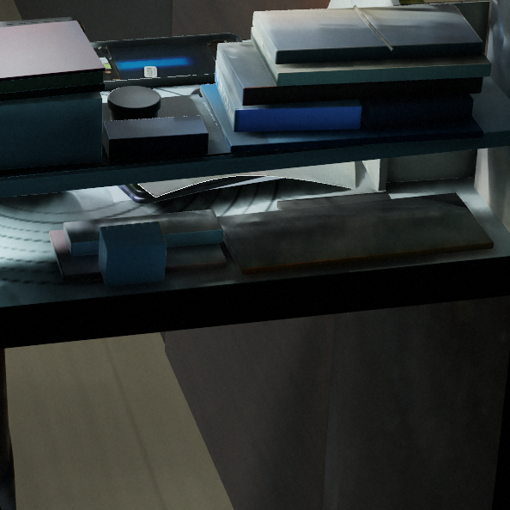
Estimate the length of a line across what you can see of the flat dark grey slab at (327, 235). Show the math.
Actual size: about 17.5 cm
Opposite edges: (226, 246), (478, 220)
Size in the image = sqrt((478 - 226)^2 + (246 - 220)^2) = 253 px
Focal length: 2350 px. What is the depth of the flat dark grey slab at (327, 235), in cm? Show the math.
Depth = focal length * actual size / size in the image = 2350 * 17.5 / 253 = 162.5 cm
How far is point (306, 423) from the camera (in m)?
2.251
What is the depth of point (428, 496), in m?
1.819
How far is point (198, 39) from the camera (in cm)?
183.8
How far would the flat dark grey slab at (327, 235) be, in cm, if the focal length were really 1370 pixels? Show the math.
Depth = focal length * actual size / size in the image = 1370 * 17.5 / 253 = 94.8 cm
